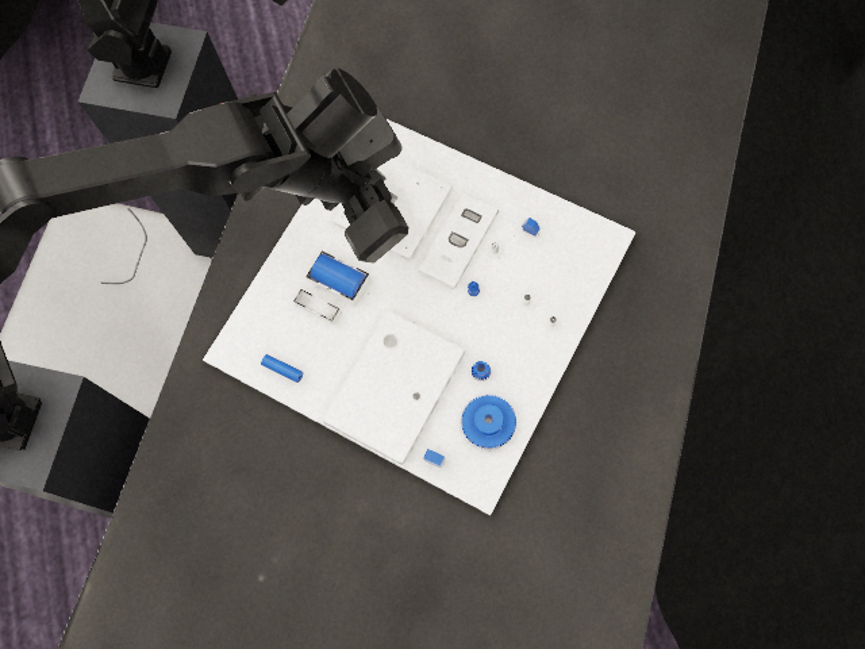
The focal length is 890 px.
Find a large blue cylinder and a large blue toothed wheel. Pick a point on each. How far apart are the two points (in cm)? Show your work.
Large blue cylinder: at (341, 280), depth ~ 104.8 cm
Large blue toothed wheel: at (507, 415), depth ~ 100.8 cm
Difference across the image ~ 24.6 cm
Depth difference = 104.8 - 100.8 = 4.0 cm
Straight-line distance = sqrt(difference across the image**2 + depth difference**2) = sqrt(24.6**2 + 4.0**2) = 24.9 cm
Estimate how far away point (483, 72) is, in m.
1.18
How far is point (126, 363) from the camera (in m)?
1.62
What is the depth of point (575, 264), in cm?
107.3
